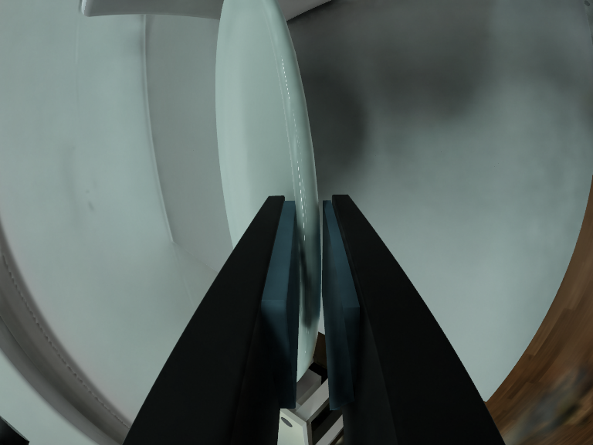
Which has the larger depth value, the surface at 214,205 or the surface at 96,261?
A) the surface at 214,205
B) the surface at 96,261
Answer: B) the surface at 96,261
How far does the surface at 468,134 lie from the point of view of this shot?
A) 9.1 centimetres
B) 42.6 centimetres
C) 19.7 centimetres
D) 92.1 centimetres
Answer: C) 19.7 centimetres
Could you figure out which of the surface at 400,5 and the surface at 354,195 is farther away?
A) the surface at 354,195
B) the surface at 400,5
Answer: A) the surface at 354,195
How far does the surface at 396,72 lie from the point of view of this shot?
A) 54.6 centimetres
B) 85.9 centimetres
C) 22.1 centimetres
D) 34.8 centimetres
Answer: C) 22.1 centimetres
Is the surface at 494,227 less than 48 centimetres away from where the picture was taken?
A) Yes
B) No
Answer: A) Yes
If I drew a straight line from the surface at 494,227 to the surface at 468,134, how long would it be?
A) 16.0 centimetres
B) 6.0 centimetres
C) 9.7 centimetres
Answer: C) 9.7 centimetres
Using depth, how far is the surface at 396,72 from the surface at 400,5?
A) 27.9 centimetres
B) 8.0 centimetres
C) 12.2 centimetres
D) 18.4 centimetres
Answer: B) 8.0 centimetres
